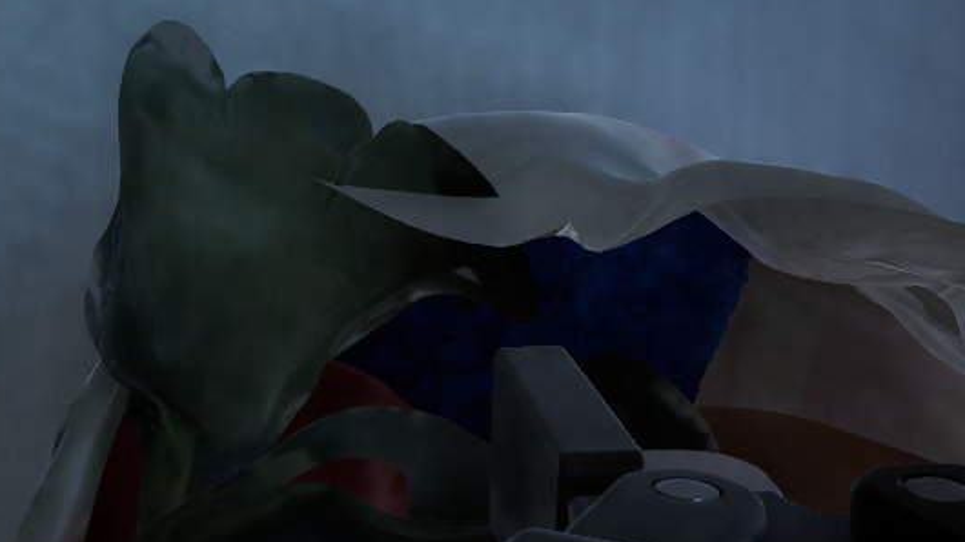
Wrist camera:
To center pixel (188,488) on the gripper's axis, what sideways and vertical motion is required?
Left by 0.006 meters and down by 0.031 meters
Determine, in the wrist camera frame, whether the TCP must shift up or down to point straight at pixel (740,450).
Down
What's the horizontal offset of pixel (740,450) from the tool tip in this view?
Right by 0.091 meters
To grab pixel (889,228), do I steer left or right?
Right
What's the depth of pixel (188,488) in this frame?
0.236 meters
